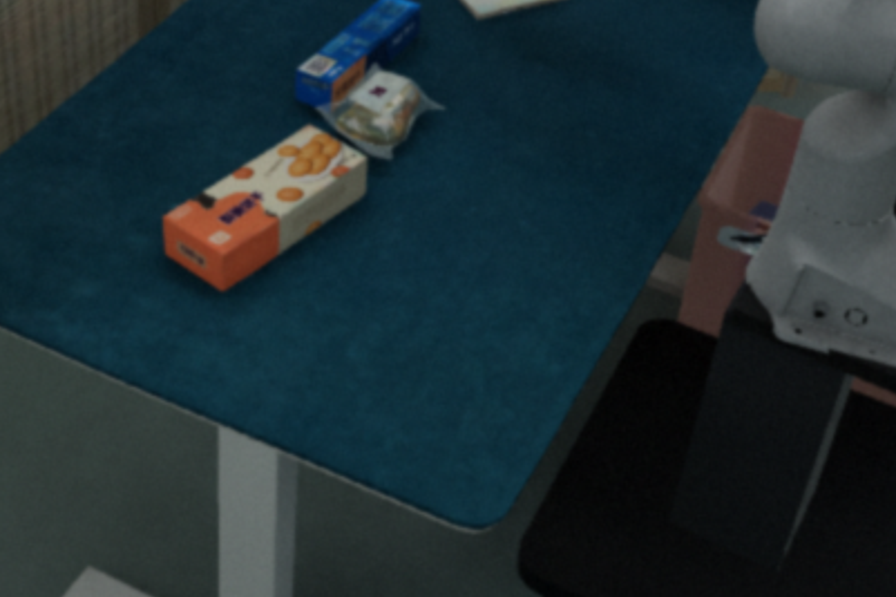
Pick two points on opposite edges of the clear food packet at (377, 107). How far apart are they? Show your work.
True span ≈ 8.6 cm
Edges: (356, 85), (406, 137)
Span in the image = √((406 − 356)² + (137 − 85)²) = 72 px
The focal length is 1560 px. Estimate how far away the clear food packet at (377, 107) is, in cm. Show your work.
Distance = focal length × true span ÷ span in the image = 1560 × 8.6 ÷ 72 = 186.3 cm
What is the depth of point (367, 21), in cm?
196.3
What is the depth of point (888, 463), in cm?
233.2
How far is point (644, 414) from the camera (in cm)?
235.9
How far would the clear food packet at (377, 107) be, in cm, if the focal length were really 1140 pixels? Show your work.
Distance = focal length × true span ÷ span in the image = 1140 × 8.6 ÷ 72 = 136.2 cm
